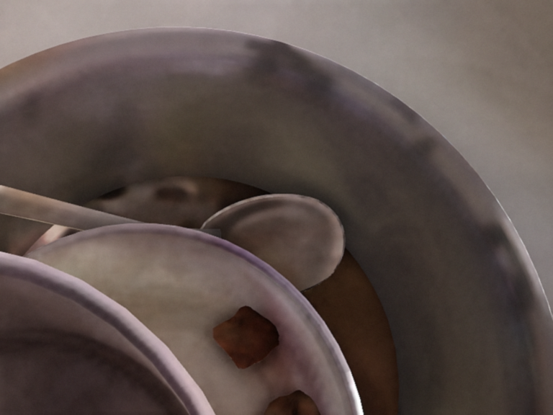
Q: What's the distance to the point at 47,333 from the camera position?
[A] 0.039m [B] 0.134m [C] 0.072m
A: [B] 0.134m
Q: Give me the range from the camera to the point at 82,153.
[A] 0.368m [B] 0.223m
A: [B] 0.223m
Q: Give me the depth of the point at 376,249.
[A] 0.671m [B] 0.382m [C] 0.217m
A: [C] 0.217m
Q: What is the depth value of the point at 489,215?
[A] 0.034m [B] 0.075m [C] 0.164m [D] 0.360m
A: [C] 0.164m
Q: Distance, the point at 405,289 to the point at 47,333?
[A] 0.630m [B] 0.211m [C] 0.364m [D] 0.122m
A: [D] 0.122m
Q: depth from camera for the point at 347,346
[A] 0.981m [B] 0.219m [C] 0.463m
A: [B] 0.219m
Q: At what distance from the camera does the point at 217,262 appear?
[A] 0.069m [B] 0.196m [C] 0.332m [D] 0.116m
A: [B] 0.196m
